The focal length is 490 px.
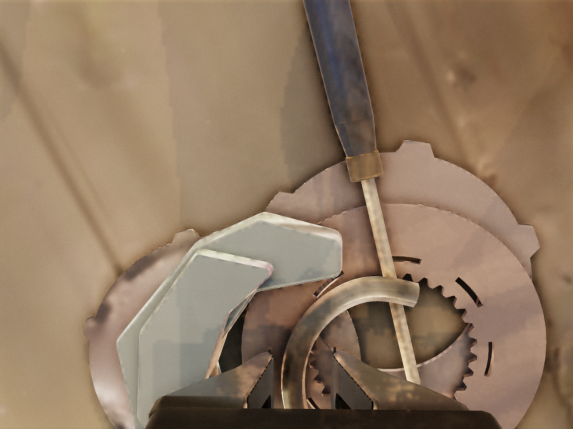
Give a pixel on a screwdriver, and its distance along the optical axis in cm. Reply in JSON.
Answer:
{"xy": [348, 91], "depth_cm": 15.1}

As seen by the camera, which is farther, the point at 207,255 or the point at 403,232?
the point at 403,232

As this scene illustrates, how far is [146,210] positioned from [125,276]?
26 mm

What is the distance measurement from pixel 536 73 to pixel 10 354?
21.8 cm

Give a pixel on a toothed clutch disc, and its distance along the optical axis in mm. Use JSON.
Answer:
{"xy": [506, 378], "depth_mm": 177}

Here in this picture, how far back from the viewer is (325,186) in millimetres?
167

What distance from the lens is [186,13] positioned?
0.162 meters

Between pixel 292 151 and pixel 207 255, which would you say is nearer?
pixel 207 255

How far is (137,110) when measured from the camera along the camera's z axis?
169mm

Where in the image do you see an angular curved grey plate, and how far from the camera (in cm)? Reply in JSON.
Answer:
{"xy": [160, 367], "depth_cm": 15.7}

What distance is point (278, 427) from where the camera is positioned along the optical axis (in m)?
0.089

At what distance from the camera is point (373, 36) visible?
0.526ft

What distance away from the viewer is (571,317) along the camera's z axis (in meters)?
0.177

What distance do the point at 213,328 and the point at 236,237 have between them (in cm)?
3.0

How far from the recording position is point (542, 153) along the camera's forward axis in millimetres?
166

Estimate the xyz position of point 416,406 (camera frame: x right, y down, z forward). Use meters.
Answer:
(0.026, 0.039, 0.098)

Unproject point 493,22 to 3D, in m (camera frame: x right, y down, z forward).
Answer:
(0.067, -0.062, 0.158)

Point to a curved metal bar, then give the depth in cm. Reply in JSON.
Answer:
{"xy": [298, 338], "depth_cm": 16.4}

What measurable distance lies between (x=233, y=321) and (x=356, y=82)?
0.084 m

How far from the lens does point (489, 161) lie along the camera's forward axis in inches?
6.58
